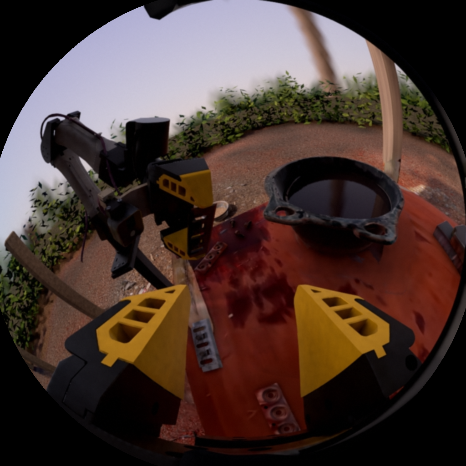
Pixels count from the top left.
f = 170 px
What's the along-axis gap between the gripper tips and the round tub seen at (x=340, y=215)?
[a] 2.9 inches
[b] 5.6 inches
b
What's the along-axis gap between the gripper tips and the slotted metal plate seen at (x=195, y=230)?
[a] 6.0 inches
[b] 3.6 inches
b
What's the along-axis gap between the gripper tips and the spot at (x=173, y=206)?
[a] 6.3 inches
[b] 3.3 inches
a
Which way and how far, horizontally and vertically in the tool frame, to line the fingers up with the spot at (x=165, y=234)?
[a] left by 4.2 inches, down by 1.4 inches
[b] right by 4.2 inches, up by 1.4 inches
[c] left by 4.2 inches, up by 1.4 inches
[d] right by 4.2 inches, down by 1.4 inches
a
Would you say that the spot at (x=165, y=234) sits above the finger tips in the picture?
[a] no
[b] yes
b
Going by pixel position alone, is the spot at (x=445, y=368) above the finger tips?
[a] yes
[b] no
b
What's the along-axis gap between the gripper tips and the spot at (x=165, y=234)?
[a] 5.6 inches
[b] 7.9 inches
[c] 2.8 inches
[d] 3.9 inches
a
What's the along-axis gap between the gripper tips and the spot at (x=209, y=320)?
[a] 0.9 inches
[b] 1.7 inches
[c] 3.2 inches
c
